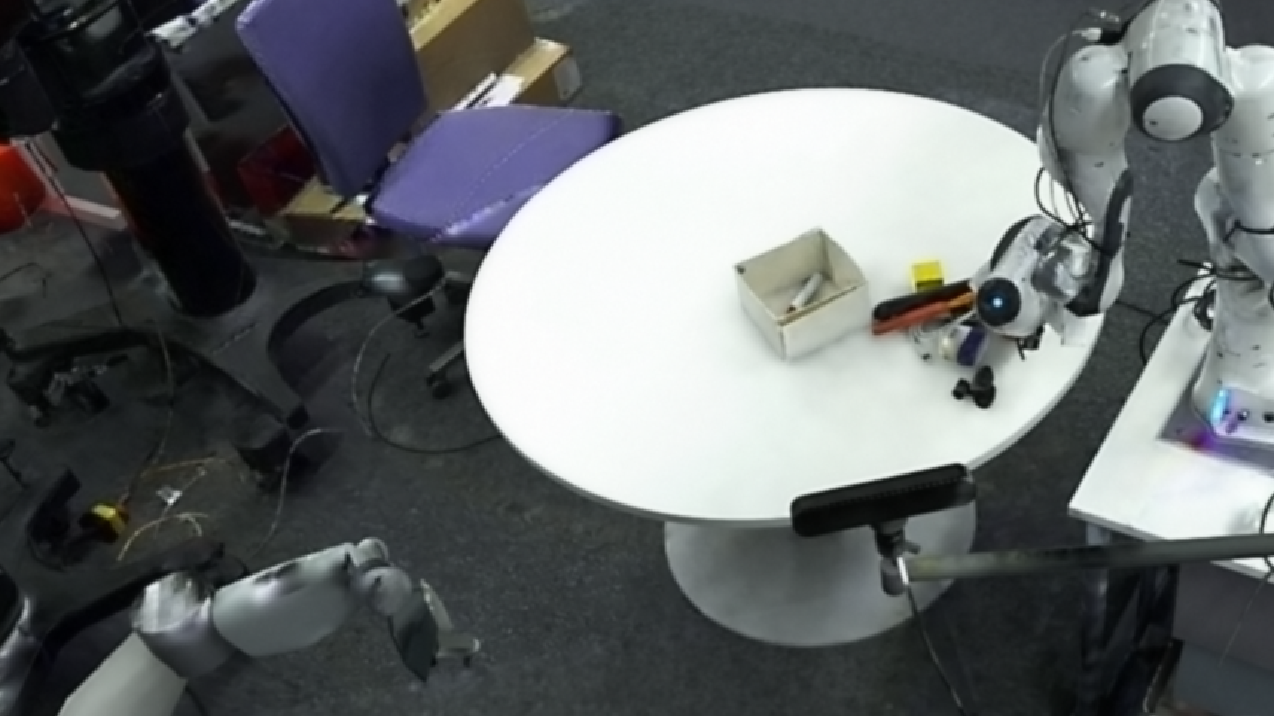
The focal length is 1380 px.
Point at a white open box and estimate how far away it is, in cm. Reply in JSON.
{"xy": [791, 262], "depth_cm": 249.8}
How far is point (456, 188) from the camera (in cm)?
321.7
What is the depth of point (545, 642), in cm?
298.5
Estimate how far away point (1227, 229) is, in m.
1.898
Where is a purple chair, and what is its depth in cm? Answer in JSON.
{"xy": [363, 64], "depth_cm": 320.5}
